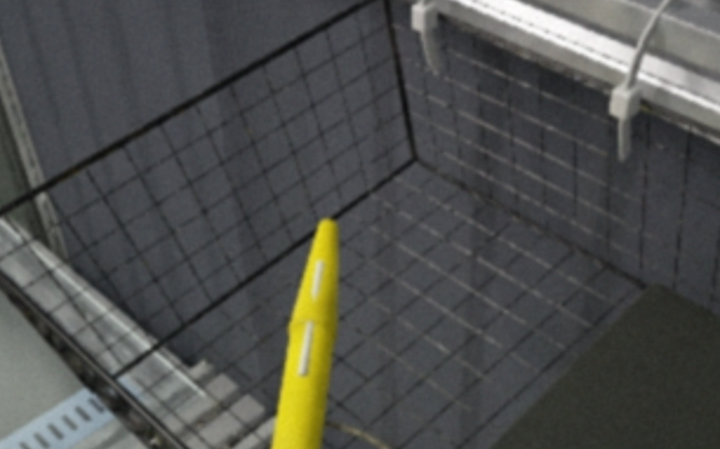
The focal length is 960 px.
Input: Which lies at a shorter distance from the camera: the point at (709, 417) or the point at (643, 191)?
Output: the point at (709, 417)
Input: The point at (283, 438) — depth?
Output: roughly 274 millimeters
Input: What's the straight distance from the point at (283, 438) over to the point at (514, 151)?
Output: roughly 147 millimeters
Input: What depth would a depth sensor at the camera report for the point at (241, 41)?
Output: roughly 464 millimeters
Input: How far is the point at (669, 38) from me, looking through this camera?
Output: roughly 252 millimeters
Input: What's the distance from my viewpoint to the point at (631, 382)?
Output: roughly 274 millimeters
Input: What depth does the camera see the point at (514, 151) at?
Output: roughly 360 millimeters
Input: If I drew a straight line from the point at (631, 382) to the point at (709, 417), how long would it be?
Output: roughly 23 millimeters
